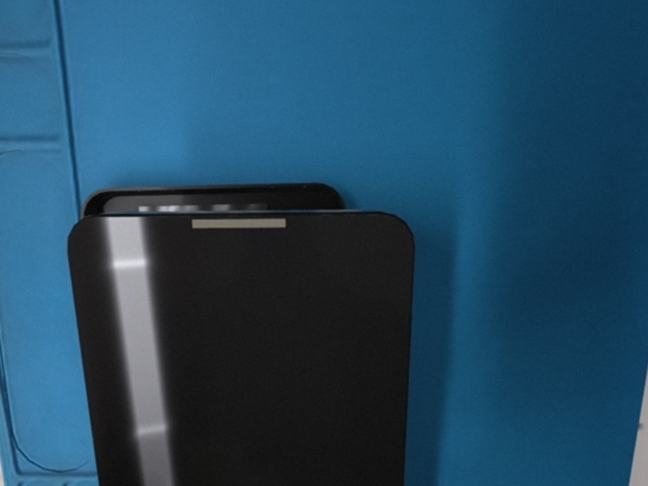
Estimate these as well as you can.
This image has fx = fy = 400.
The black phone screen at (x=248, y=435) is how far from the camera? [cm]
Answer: 8.5 cm.
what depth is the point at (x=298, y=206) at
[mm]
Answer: The camera is 115 mm from the point at (x=298, y=206).
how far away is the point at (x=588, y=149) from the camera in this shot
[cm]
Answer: 11.8 cm from the camera.
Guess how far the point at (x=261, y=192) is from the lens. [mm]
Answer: Its depth is about 114 mm.
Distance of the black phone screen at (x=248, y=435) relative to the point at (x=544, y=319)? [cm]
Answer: Looks like 9.3 cm.
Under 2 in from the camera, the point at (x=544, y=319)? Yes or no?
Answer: no
